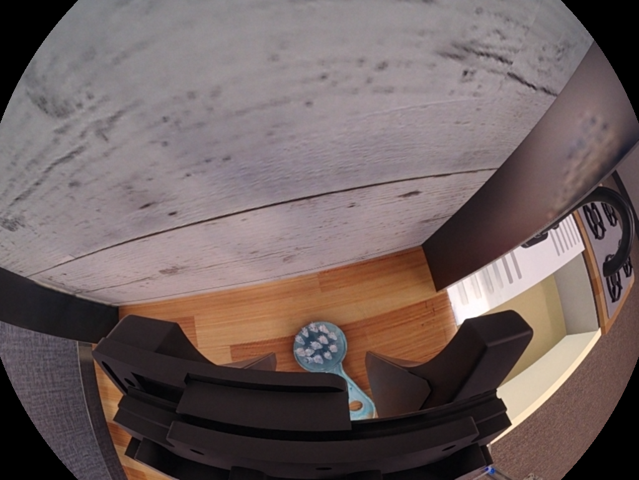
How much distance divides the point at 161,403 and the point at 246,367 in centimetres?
6.4

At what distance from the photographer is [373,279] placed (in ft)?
0.638

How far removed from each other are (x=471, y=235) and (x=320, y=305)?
12.7cm

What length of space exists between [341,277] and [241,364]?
118 millimetres

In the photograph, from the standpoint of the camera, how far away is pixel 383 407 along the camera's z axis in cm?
9.9

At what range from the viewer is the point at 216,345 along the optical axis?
172 mm

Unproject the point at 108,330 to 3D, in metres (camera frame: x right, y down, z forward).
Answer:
(-0.209, 0.090, 0.153)

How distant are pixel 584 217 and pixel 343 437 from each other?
20.03 inches

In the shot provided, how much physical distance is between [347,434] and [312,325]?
0.447 feet

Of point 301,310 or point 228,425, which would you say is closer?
point 228,425

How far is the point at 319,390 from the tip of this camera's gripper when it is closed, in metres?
0.124

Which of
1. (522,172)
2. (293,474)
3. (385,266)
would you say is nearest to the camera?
(293,474)

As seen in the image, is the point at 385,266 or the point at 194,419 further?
the point at 385,266

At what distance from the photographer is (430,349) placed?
0.171m

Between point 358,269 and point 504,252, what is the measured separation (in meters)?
0.119

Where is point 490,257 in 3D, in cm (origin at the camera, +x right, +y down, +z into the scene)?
(10.5, 1.1, 11.7)

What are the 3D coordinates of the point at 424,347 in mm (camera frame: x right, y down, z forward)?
(90, 92, 172)

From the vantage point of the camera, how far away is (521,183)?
0.272 ft

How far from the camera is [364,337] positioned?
177mm

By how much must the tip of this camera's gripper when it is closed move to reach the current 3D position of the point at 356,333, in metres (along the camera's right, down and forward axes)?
(0.029, -0.004, 0.032)

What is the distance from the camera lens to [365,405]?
0.152 m

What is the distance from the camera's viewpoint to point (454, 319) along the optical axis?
18.0 cm

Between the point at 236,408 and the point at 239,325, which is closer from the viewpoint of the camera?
the point at 236,408

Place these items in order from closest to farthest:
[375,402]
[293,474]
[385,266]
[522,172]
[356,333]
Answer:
[293,474] < [522,172] < [375,402] < [356,333] < [385,266]

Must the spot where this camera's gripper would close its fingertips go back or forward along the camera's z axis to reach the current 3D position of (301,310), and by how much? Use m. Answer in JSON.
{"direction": "forward", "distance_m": 0.039}

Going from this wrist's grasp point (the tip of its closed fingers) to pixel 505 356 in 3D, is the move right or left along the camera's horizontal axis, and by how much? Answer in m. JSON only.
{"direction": "right", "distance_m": 0.046}

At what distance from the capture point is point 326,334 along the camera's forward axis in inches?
6.59
